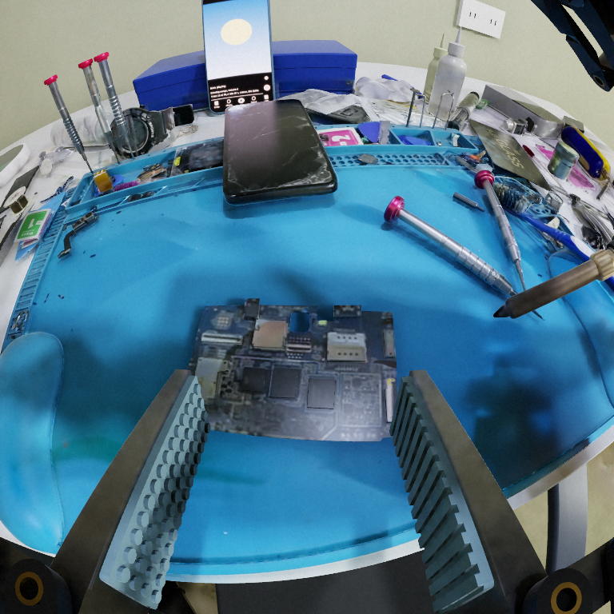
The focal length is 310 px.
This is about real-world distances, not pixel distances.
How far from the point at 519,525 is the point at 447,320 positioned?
122 millimetres

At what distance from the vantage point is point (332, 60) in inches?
10.87

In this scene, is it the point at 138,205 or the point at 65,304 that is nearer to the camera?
the point at 65,304

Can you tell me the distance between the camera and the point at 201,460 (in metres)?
0.111

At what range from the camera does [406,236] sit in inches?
7.04

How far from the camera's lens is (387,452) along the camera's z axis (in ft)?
0.371

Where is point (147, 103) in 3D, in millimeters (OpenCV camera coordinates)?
(-198, -253, 284)

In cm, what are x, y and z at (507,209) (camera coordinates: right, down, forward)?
(15.4, -7.5, 19.1)

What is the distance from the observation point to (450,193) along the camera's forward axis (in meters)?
0.206

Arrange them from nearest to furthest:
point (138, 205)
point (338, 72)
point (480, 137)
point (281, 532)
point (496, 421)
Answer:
point (281, 532) < point (496, 421) < point (138, 205) < point (480, 137) < point (338, 72)

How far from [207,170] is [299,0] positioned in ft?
1.612

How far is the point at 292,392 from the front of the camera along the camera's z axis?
123 millimetres

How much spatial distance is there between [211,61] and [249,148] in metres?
0.176

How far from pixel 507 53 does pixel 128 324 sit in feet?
2.953

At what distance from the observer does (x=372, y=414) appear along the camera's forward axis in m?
0.118

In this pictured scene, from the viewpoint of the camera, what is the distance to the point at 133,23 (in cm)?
32.3

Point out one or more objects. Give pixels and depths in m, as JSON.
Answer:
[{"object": "black cracked phone", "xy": [264, 145], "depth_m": 0.204}, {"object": "green wipes packet", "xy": [37, 224], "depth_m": 0.185}, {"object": "circuit board", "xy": [325, 379], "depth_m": 0.126}]

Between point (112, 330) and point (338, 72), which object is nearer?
point (112, 330)
